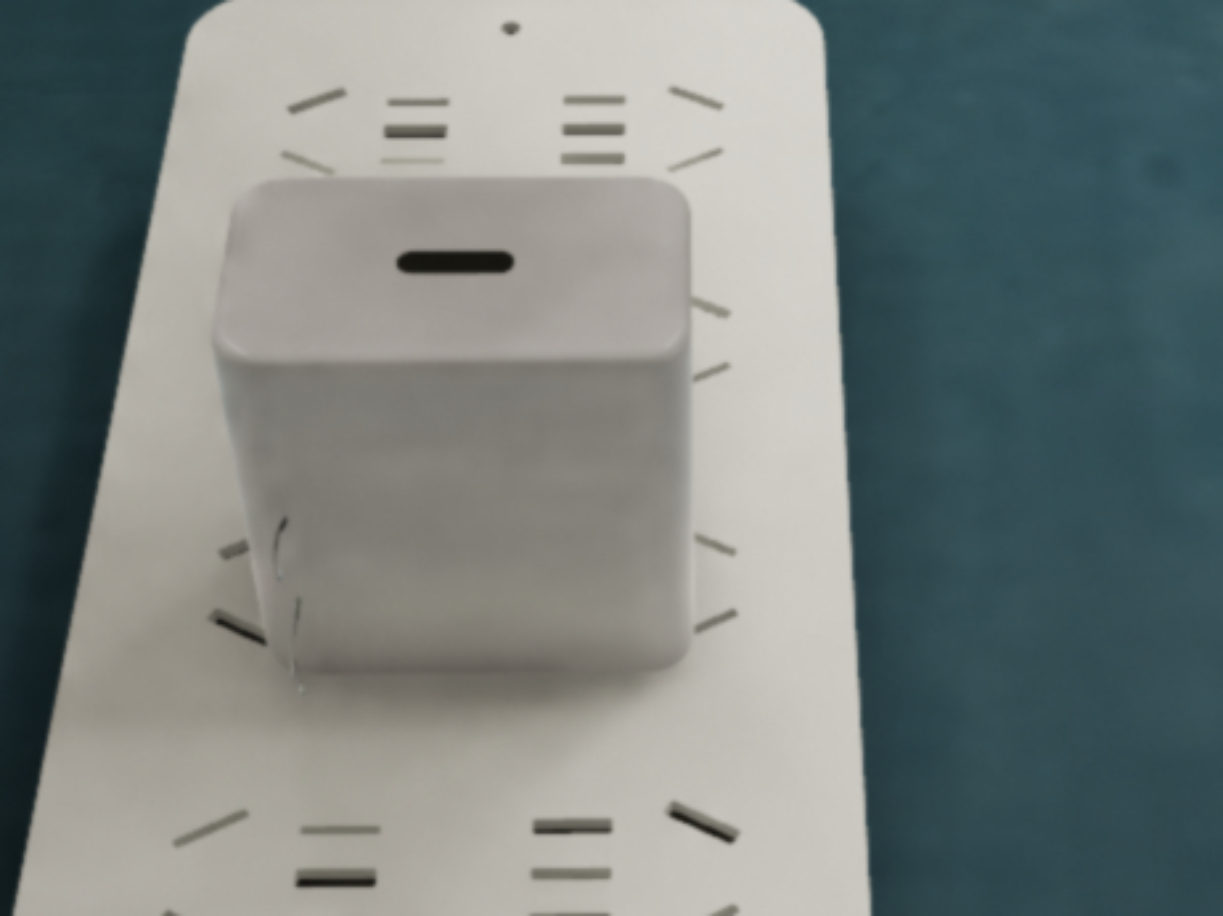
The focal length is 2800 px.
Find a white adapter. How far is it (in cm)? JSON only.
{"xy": [419, 345], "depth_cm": 28.6}
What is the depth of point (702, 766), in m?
0.313
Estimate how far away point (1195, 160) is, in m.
0.432
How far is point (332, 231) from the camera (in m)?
0.298
